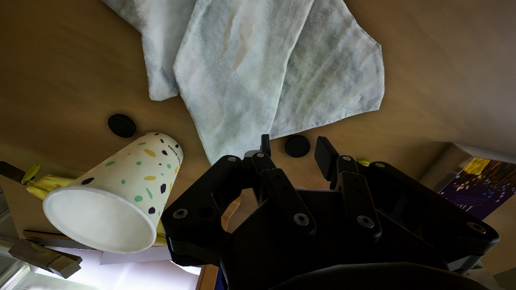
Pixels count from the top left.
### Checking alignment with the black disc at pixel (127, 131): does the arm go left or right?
Left

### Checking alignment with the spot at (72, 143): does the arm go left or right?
Left

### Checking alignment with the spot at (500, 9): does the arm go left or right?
Right

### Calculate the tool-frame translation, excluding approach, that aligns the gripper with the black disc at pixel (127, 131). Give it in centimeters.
Left: 19.5 cm, down: 1.5 cm

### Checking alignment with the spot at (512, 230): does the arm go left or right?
Right

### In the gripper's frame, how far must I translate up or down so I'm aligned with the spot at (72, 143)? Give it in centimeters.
Down: 3.9 cm

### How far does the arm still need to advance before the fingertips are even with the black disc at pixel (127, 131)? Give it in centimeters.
6.1 cm

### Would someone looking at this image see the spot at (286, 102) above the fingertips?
Yes

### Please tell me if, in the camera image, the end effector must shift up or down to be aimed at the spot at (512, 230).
Down

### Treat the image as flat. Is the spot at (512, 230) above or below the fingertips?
Below

